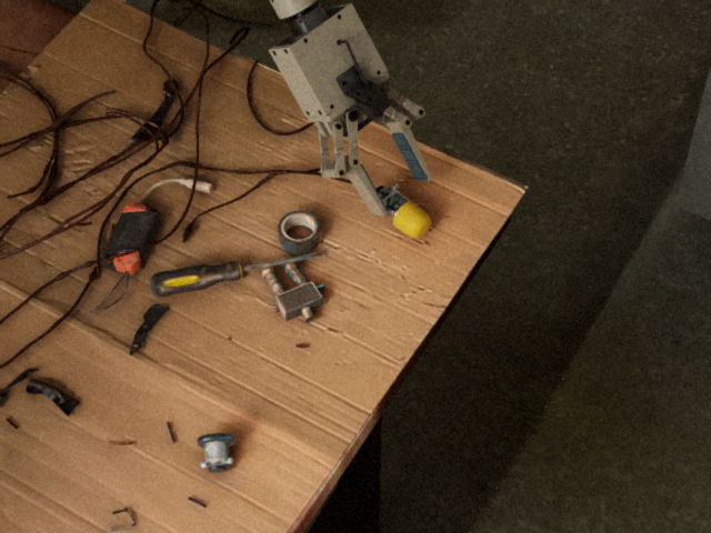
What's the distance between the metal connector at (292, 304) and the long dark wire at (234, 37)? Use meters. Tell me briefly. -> Close to 0.38 m.
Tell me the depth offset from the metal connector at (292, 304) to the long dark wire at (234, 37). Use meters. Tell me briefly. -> Estimated 0.24 m.
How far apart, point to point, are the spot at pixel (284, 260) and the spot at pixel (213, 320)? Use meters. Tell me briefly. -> Around 0.09 m.
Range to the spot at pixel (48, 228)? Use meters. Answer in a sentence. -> It's about 1.67 m away.
